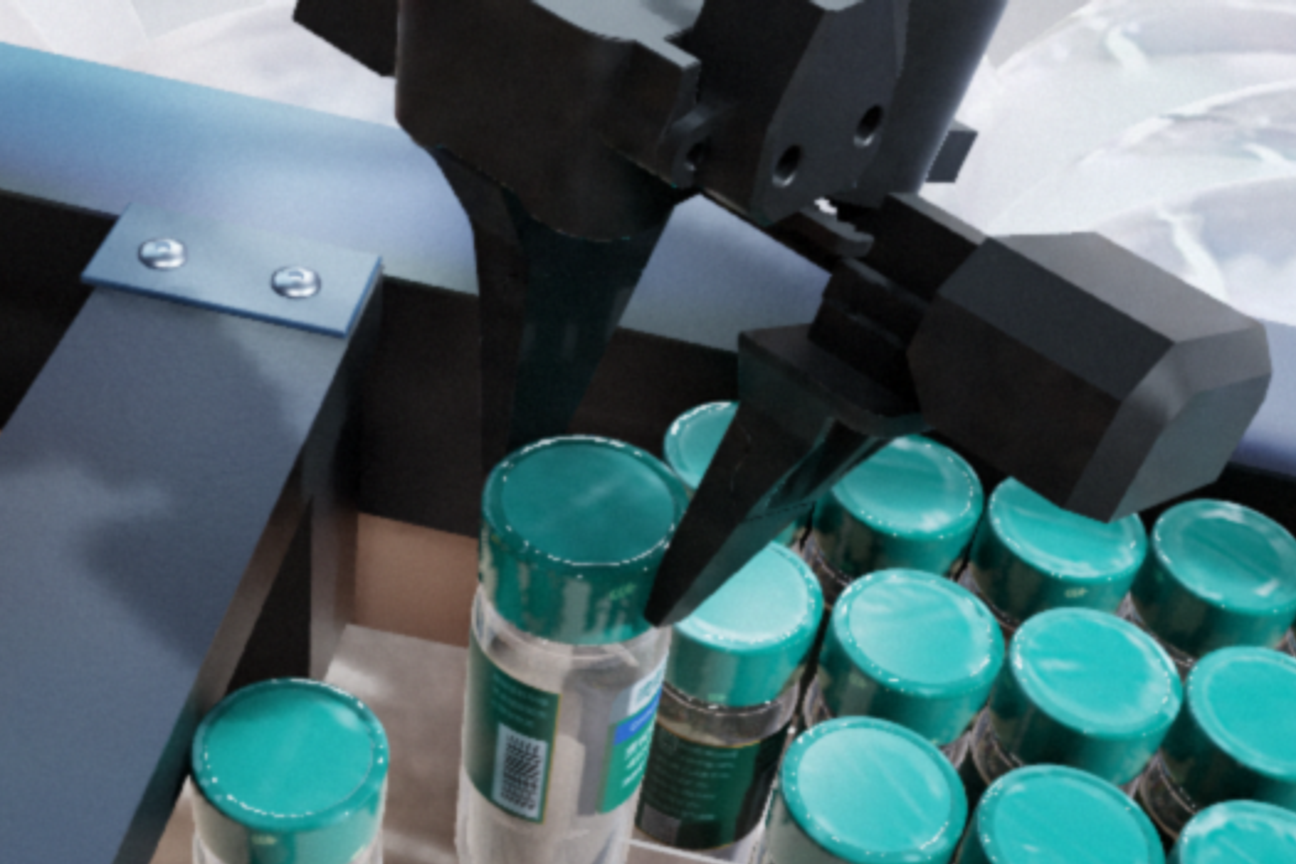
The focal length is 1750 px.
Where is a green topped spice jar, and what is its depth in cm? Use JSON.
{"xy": [593, 554], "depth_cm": 33.1}
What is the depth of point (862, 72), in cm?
23.3
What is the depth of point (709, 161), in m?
0.233
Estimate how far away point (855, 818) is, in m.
0.372
